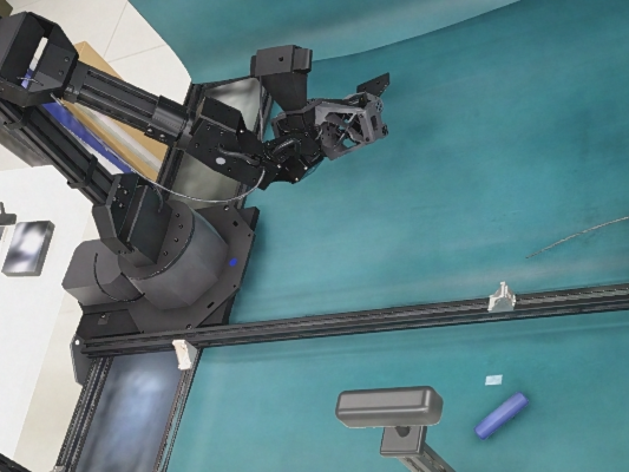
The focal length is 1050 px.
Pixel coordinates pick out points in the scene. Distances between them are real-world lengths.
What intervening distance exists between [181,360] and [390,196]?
13.32 inches

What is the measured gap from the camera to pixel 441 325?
45.44 inches

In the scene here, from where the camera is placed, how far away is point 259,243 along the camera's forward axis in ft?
4.680

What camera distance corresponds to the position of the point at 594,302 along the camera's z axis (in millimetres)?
1050

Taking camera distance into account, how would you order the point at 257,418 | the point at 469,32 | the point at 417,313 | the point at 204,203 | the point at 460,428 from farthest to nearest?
the point at 204,203 > the point at 469,32 > the point at 257,418 > the point at 417,313 > the point at 460,428

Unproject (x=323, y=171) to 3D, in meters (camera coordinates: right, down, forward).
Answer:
(0.013, -0.088, 1.440)

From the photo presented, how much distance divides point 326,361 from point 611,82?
473 millimetres

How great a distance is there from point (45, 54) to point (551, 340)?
0.612 meters

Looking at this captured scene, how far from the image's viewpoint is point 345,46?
155.4 cm

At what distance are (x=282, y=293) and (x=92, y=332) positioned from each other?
0.302 m

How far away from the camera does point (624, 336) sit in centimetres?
105.4

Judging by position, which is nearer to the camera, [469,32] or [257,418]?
[257,418]

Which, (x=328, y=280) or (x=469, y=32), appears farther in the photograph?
(x=469, y=32)

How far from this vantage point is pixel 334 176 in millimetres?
1423

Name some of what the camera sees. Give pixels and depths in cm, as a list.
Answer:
- purple-blue cylinder (510, 410): 105.9 cm
- metal bracket (504, 302): 108.6 cm

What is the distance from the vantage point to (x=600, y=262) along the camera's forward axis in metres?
1.120

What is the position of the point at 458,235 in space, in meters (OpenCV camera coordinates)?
(0.170, -0.001, 1.246)

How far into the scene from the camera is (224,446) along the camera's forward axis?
4.105 feet
